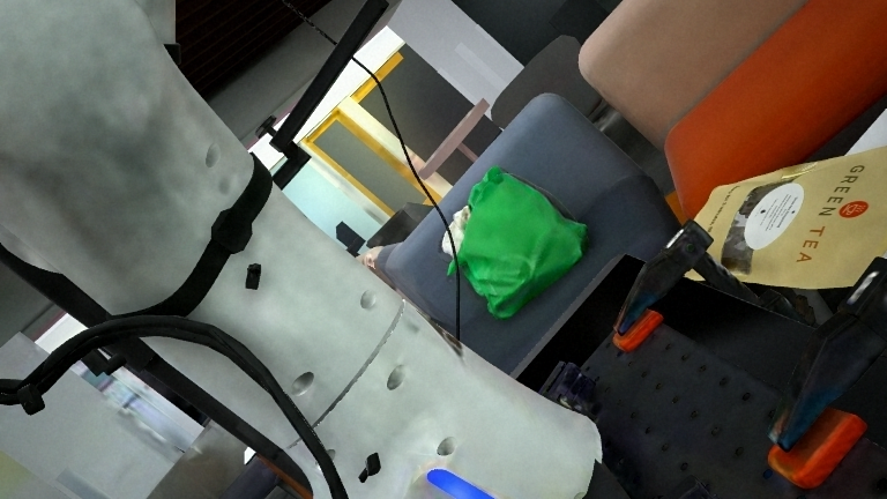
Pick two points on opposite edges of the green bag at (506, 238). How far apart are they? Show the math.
True span ~ 34.6 cm
Endpoints: (467, 199), (551, 283)
Span in the image = sqrt((551 - 467)**2 + (283 - 199)**2) = 119 px
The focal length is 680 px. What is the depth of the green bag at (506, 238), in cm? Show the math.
Depth = focal length * true span / span in the image = 680 * 34.6 / 119 = 197.7 cm
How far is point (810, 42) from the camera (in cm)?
149.6
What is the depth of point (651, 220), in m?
1.605
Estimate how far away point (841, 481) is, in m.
0.283
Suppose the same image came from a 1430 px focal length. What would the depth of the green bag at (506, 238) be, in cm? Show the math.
Depth = focal length * true span / span in the image = 1430 * 34.6 / 119 = 415.8 cm
